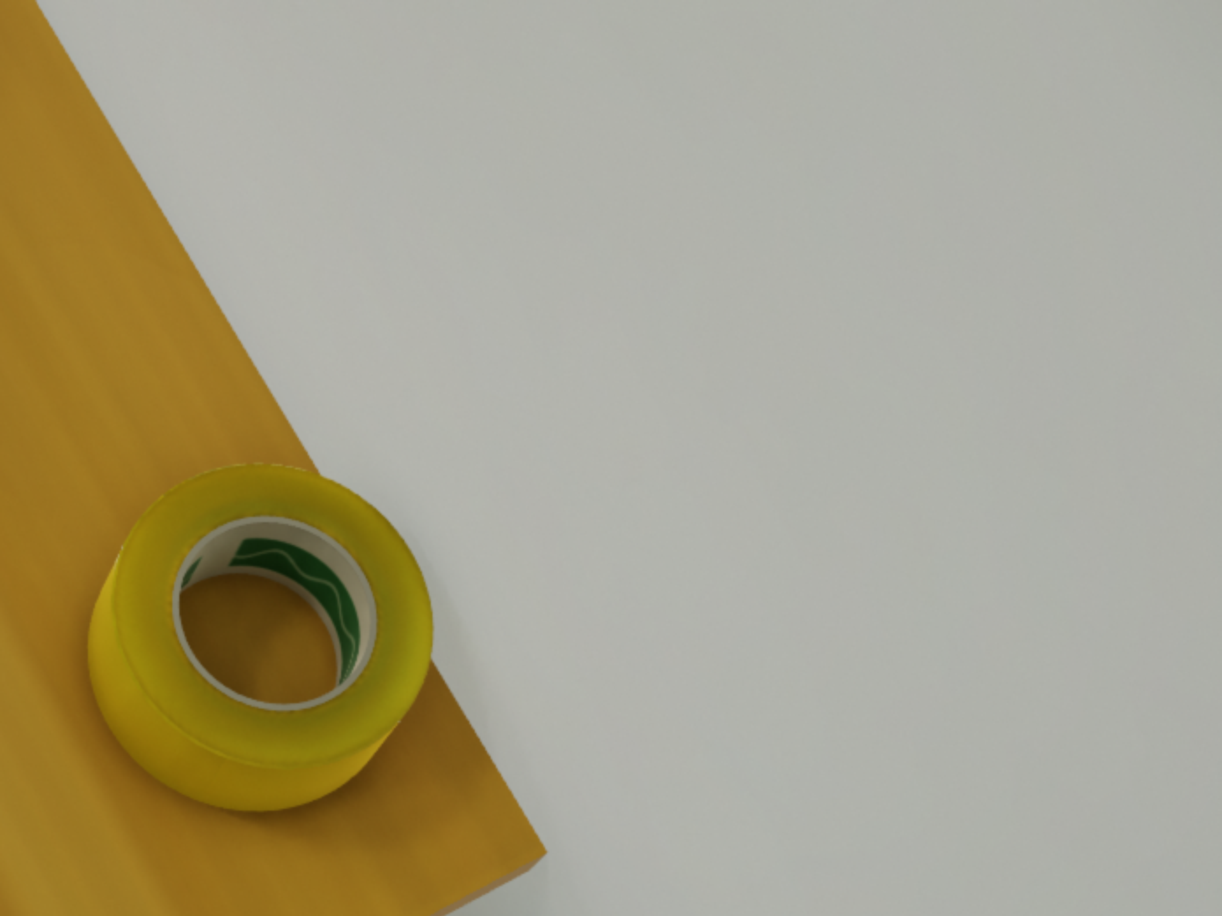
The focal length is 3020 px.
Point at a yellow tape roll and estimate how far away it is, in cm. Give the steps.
Pixel: (217, 533)
Edges: (183, 794), (338, 483)
Span in pixels = √((338 - 183)² + (794 - 483)²) = 347 px
Actual span ≈ 13.9 cm
Depth = focal length · actual span / span in pixels = 3020 · 13.9 / 347 = 121.0 cm
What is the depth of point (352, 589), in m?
1.214
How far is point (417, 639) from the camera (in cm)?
120.2
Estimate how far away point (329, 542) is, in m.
1.207
